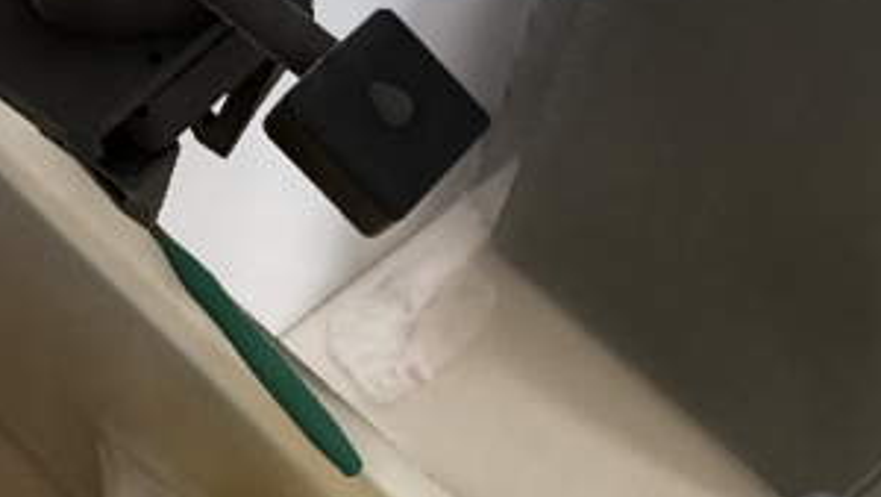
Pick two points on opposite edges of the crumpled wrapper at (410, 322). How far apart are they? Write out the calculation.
Real size ≈ 13.8 cm
Endpoints: (377, 285), (446, 361)
Size in the image = √((446 - 377)² + (361 - 285)²) = 103 px
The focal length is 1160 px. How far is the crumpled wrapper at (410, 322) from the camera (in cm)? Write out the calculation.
Depth = focal length × real size / size in the image = 1160 × 13.8 / 103 = 155.4 cm
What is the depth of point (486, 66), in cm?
139.3
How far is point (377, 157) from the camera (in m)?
0.28
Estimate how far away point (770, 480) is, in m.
1.46
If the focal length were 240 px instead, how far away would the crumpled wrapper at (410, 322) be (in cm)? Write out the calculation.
Depth = focal length × real size / size in the image = 240 × 13.8 / 103 = 32.2 cm
